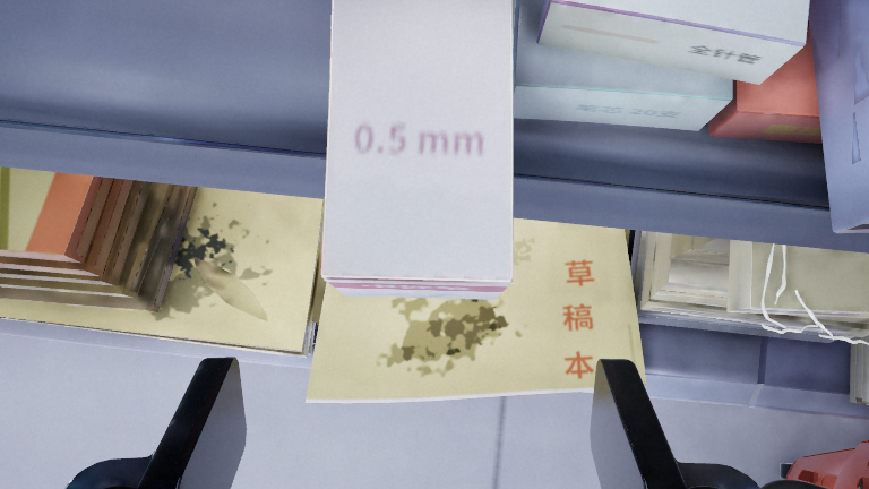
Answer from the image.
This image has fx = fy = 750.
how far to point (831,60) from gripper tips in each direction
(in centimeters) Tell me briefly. 12.1 centimetres right, 4.6 centimetres up and 9.4 centimetres forward.
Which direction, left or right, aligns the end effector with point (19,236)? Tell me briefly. Left, as far as I can tell.
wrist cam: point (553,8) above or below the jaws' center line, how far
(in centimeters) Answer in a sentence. That's 6.2 centimetres up, gripper frame.
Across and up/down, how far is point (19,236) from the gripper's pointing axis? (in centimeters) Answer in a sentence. It's 26.5 centimetres left and 11.0 centimetres down in the gripper's frame.
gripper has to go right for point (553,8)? yep
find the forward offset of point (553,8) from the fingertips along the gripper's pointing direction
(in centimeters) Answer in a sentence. It's 8.1 centimetres.
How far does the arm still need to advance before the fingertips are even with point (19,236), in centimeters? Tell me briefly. 31.1 centimetres in the pointing direction.
